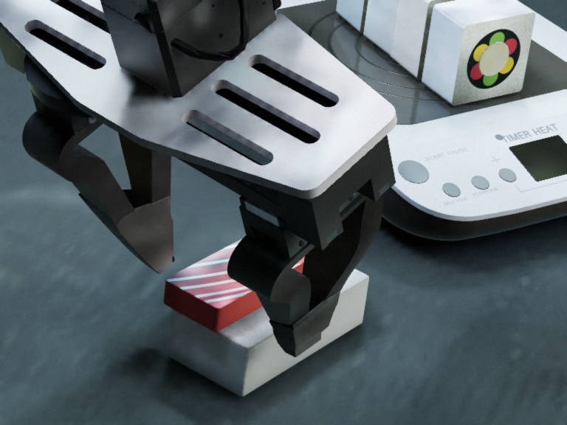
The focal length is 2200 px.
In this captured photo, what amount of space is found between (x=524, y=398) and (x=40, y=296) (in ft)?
0.60

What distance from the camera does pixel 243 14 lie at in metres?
0.68

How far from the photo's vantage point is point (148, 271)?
846 mm

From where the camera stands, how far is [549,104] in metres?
0.93

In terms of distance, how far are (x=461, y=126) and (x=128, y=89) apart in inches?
9.46

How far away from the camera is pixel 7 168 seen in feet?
2.96

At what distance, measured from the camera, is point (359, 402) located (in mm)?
785

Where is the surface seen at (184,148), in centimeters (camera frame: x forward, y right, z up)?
(67.3, -3.0, 2.0)

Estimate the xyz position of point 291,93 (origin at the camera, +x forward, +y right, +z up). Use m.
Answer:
(0.682, 0.002, 0.037)

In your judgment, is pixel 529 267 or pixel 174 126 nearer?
pixel 174 126

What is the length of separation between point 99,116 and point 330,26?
11.61 inches

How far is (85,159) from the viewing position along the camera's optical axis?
75.0cm

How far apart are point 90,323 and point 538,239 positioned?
0.654 ft

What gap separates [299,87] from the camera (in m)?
0.69

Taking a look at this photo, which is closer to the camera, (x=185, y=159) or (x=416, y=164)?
(x=185, y=159)

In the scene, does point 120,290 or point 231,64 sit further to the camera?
point 120,290

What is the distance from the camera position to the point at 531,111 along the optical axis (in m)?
0.92

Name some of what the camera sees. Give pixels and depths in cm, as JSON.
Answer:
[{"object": "white sushi slice", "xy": [382, 37], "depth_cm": 95.0}, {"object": "white sushi roll", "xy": [471, 36], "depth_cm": 90.1}]
